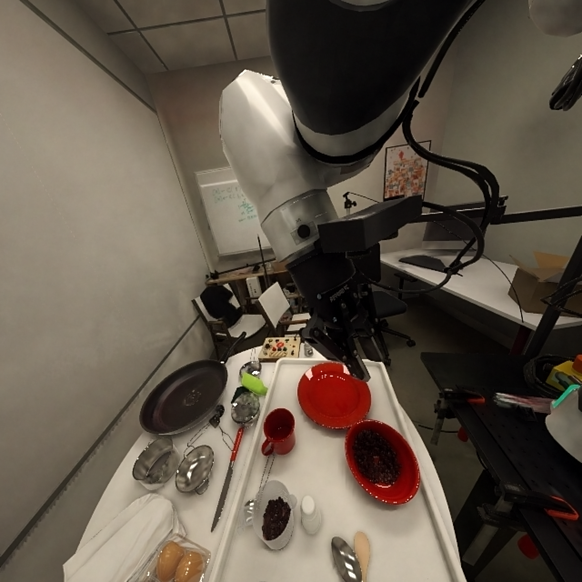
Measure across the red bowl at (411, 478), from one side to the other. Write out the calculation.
Physical size ≈ 16.1 cm
Edges: (359, 484), (405, 439)
Size in pixels = √((405 − 359)² + (484 − 439)²) = 64 px
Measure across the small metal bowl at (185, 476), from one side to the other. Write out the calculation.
Physical size ≈ 8.7 cm
Edges: (179, 465), (209, 472)
Size in pixels = √((209 − 179)² + (472 − 465)²) = 31 px
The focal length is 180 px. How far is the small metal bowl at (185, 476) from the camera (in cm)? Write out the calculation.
Depth = focal length × physical size ÷ size in pixels = 180 × 8.7 ÷ 31 = 50.5 cm
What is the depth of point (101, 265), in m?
0.938
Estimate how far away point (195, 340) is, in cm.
169.3
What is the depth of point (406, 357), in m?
1.642
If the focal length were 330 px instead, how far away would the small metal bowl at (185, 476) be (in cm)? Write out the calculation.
Depth = focal length × physical size ÷ size in pixels = 330 × 8.7 ÷ 31 = 92.6 cm
